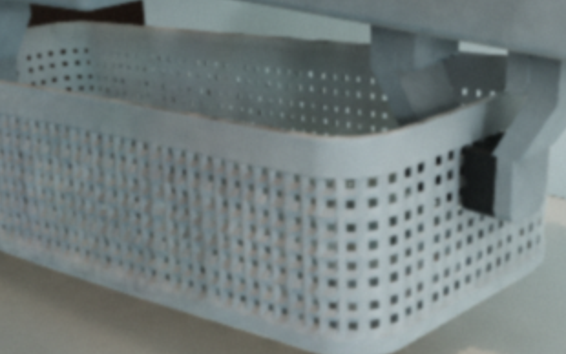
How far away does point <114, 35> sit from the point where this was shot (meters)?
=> 0.467 m.
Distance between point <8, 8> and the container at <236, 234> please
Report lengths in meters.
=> 0.178 m.
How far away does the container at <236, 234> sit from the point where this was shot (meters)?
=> 0.300 m.
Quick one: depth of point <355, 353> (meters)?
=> 0.287 m.
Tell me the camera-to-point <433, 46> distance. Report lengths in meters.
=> 0.293 m.
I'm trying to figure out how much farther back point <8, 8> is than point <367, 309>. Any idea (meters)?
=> 0.148 m.
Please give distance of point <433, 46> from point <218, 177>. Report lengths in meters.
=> 0.065 m.
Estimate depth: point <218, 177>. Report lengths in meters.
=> 0.300 m.
